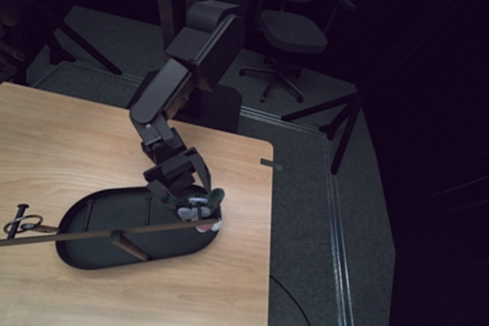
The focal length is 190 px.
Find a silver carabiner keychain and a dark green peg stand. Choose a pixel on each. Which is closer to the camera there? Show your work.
Silver carabiner keychain: at (24, 227), depth ≈ 22.1 cm
Dark green peg stand: at (107, 242), depth ≈ 37.2 cm
Depths: 22.1 < 37.2
Closer to the camera: silver carabiner keychain
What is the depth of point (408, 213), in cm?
120.6
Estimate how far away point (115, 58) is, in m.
1.538
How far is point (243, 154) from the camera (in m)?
0.552
